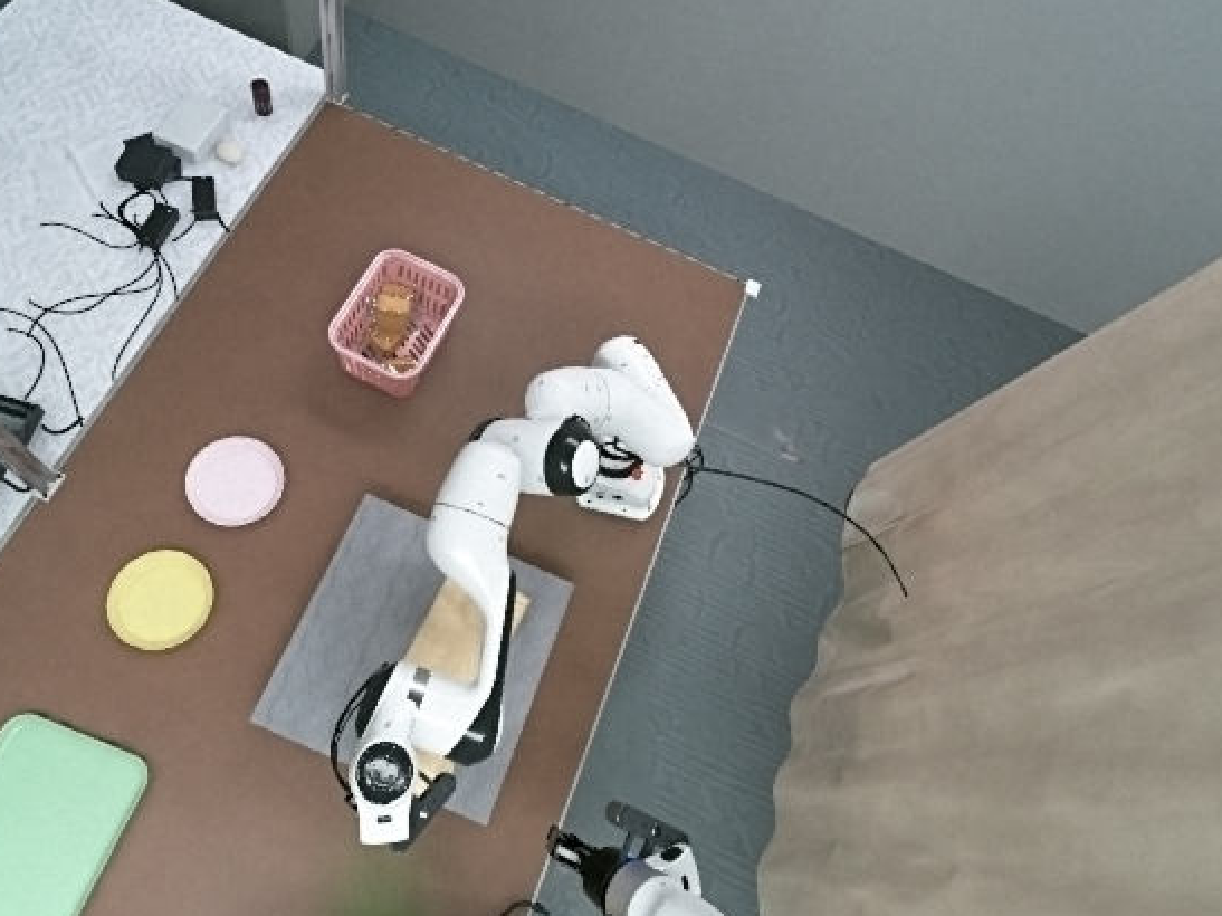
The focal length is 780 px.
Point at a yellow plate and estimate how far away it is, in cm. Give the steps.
Location: (168, 606)
Opposite edges: (107, 599), (212, 599)
Apparent size = 212 - 107 = 105 px
Physical size ≈ 18.7 cm
Distance from the camera = focal length × physical size / apparent size = 780 × 18.7 / 105 = 138.9 cm
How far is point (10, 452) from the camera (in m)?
1.37
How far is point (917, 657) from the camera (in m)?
1.37
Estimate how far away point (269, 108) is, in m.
1.95
